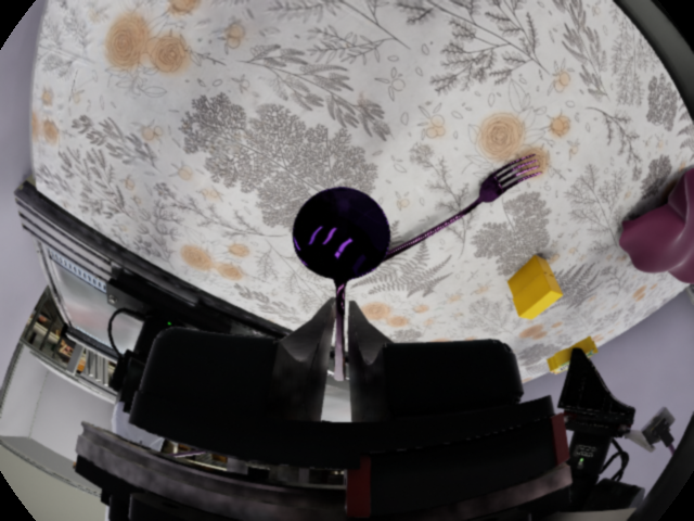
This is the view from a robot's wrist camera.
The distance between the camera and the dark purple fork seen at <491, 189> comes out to 20.0cm.
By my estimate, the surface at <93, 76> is 11.8cm from the camera.
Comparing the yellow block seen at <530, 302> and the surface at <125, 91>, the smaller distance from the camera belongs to the surface at <125, 91>.
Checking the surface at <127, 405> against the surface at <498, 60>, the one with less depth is the surface at <498, 60>.
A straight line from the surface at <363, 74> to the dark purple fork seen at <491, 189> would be 13.3cm long.
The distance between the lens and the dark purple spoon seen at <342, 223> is 11.1cm.
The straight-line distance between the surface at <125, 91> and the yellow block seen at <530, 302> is 41.4cm.
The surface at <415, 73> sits 14.3cm from the camera.
